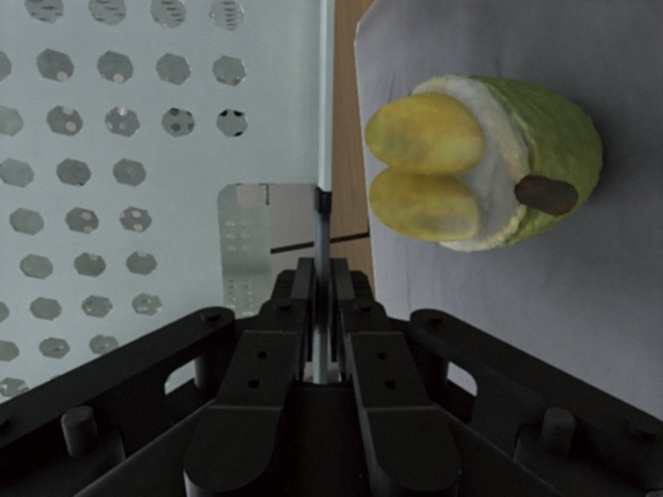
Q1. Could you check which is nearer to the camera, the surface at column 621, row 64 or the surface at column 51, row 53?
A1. surface at column 621, row 64

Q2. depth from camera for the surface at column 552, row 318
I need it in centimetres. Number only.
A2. 38.5

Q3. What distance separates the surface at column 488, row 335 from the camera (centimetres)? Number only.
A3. 10.2

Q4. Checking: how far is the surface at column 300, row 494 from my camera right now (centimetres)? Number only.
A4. 6.1

